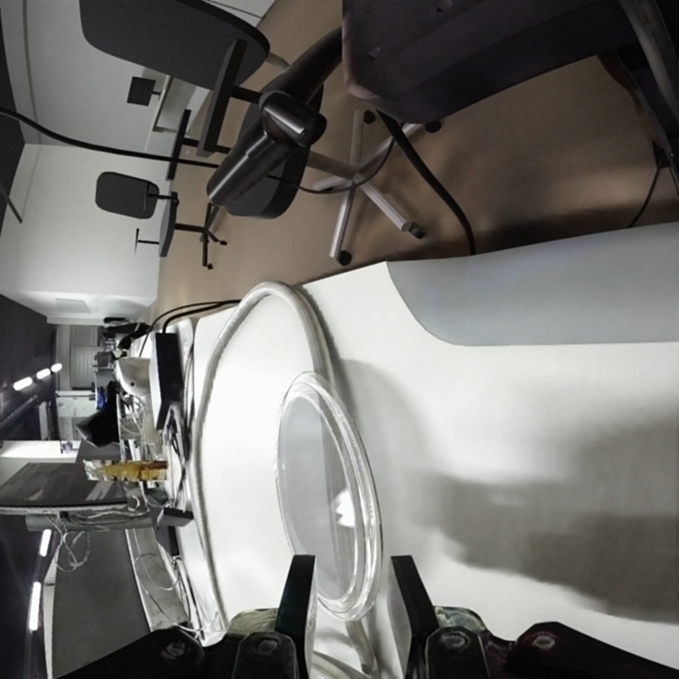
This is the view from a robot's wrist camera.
- Identify the one closer to the camera: the spot at pixel (346, 624) or the spot at pixel (190, 414).
- The closer one is the spot at pixel (346, 624).
- Identify the one closer to the camera: the spot at pixel (406, 154) or the spot at pixel (591, 323).
- The closer one is the spot at pixel (591, 323).
- Identify the one closer to the camera: the spot at pixel (208, 123) or the spot at pixel (282, 563).
- The closer one is the spot at pixel (282, 563).
- Checking: how far is the spot at pixel (226, 512) from my camera right now in centimetres?
- Approximately 30.7 cm.
- What is the Euclidean distance between the spot at pixel (591, 323) and the spot at pixel (208, 123) in centimetres?
- About 71.4 cm.
- What distance is there between the spot at pixel (190, 414) and the spot at pixel (346, 624) in centimetres?
- roughly 32.8 cm
